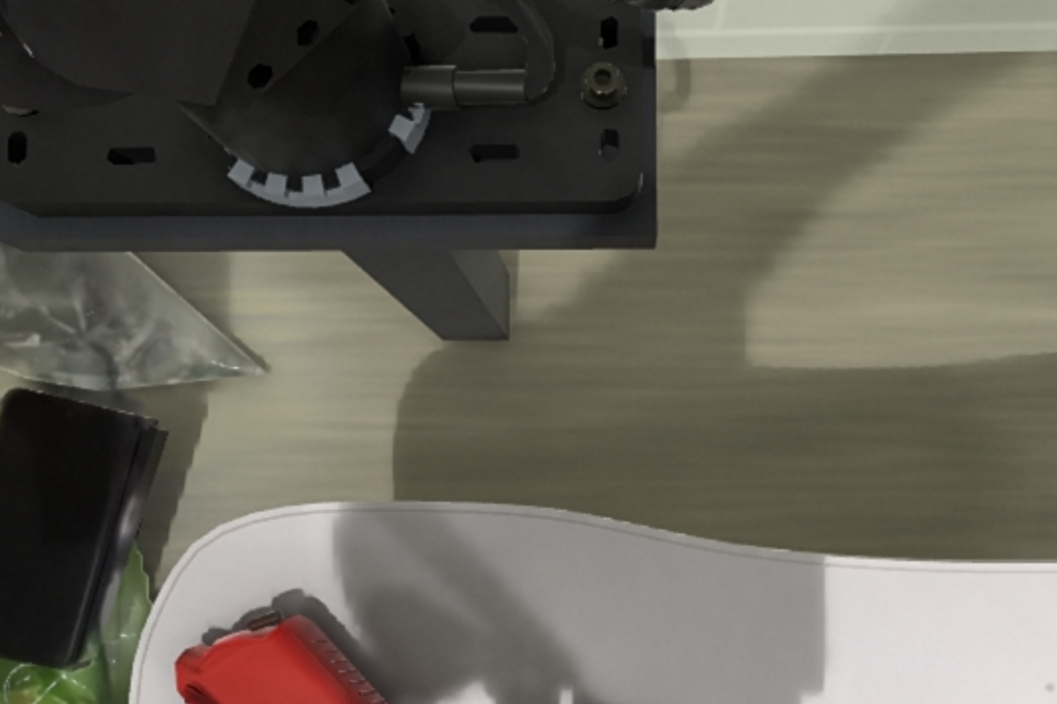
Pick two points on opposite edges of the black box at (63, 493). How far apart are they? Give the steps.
Real span: about 15.3 cm
Edges: (18, 662), (88, 402)
Apparent span = sqrt((88 - 18)^2 + (662 - 402)^2) = 269 px
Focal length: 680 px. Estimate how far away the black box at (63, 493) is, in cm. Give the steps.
Distance = focal length * real span / apparent span = 680 * 15.3 / 269 = 38.7 cm
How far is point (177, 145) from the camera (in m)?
0.208
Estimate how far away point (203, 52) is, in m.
0.119
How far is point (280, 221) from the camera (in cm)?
21.7
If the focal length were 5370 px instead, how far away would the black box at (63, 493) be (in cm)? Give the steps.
Distance = focal length * real span / apparent span = 5370 * 15.3 / 269 = 305.4 cm
